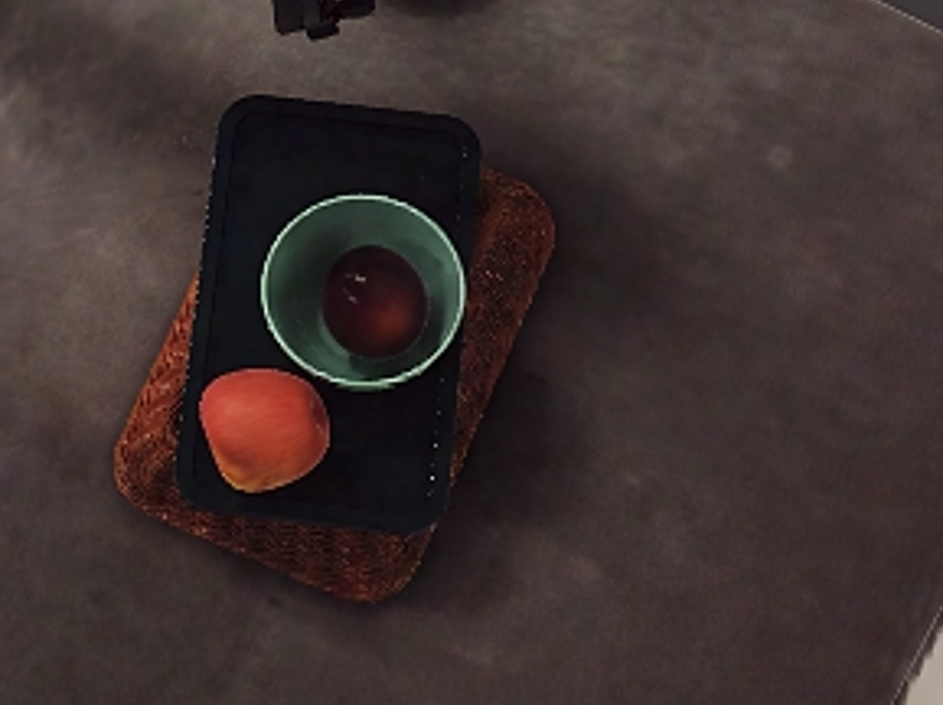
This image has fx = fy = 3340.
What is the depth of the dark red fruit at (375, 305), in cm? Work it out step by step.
Physical span ≈ 6.7 cm
Endpoints: (375, 245), (375, 358)
Span in pixels = 358 - 245 = 113 px
Depth = focal length * physical span / span in pixels = 3340 * 6.7 / 113 = 198.0 cm
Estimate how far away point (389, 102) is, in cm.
216.1
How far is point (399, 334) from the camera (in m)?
1.97
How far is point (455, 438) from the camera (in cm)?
206.3
